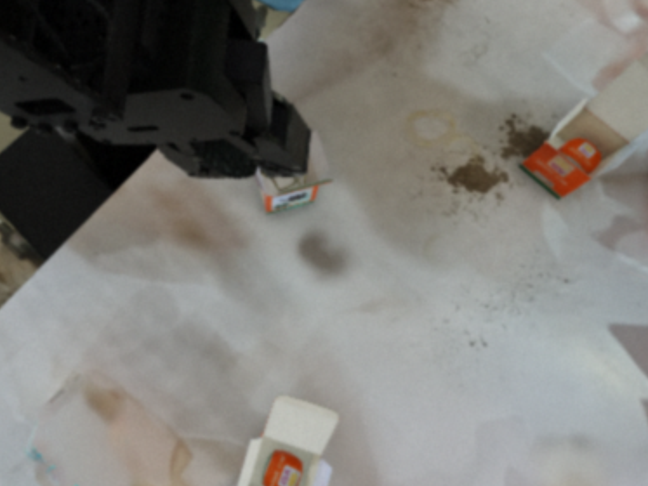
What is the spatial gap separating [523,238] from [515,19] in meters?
0.24

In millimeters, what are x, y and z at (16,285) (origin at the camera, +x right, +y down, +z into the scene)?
(-832, 114, 1168)

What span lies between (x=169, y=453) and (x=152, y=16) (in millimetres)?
362

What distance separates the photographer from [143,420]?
0.41 meters

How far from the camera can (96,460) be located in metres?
0.39

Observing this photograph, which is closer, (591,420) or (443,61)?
(591,420)

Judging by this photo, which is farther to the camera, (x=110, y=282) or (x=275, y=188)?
(x=275, y=188)

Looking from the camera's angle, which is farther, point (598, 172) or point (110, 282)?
point (598, 172)

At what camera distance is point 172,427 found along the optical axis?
1.336ft

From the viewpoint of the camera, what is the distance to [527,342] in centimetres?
47.5

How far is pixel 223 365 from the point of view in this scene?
1.411 feet

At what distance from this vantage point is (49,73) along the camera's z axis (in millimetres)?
127

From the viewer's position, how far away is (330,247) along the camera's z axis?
478 millimetres

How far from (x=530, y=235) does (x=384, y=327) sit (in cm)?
16.2

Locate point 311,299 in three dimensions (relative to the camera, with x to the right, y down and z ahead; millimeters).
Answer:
(-18, 55, 460)

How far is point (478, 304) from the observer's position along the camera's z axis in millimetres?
480

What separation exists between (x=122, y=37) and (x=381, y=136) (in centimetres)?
38.3

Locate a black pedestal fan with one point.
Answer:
[2,262]
